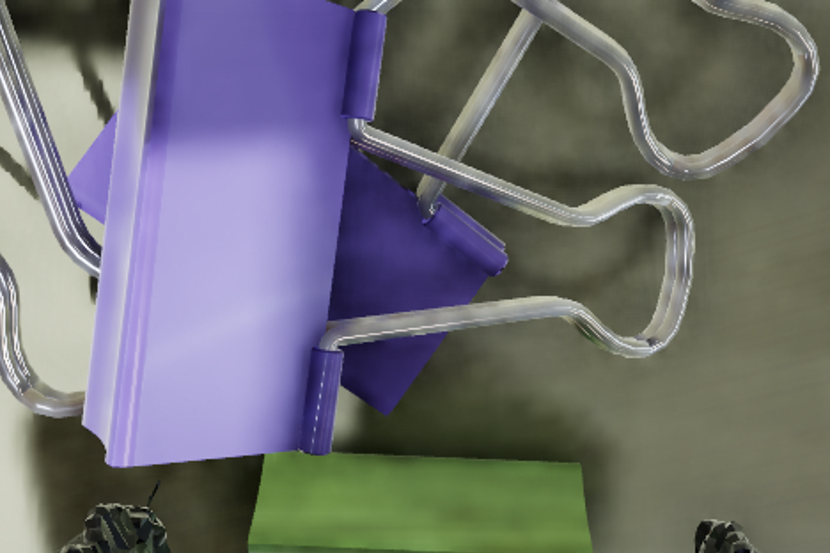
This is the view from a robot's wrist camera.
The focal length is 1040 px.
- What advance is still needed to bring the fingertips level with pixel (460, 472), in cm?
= 0.8
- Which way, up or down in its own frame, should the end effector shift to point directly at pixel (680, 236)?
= up
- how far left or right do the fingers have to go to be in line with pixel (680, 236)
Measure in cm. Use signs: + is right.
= 2.2
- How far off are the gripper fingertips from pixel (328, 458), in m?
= 0.014
